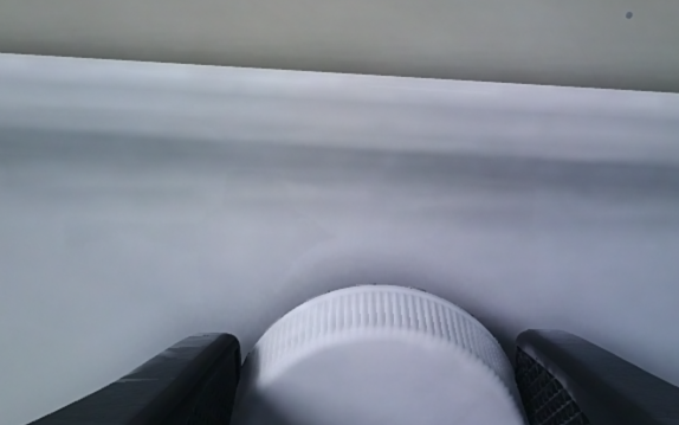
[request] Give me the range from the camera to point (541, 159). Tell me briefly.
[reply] It's 8.3cm away.
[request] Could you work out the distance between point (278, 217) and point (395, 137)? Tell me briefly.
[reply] Approximately 2.2cm.
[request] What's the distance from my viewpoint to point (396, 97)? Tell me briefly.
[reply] Close to 8.0cm.
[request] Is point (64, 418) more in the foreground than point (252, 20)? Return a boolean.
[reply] True
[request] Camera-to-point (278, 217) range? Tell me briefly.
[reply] 9.4cm or so.
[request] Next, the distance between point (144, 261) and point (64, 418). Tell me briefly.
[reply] I'd say 3.9cm.
